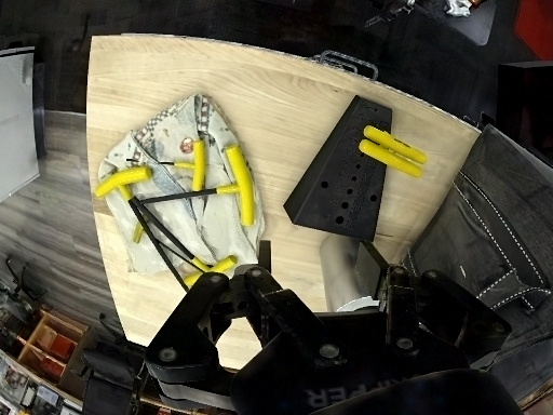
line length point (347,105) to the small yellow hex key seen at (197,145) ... 211mm
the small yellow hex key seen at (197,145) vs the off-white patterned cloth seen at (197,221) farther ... The off-white patterned cloth
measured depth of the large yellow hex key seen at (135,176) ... 361mm
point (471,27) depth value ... 327mm
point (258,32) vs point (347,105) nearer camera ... Point (347,105)
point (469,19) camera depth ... 320mm
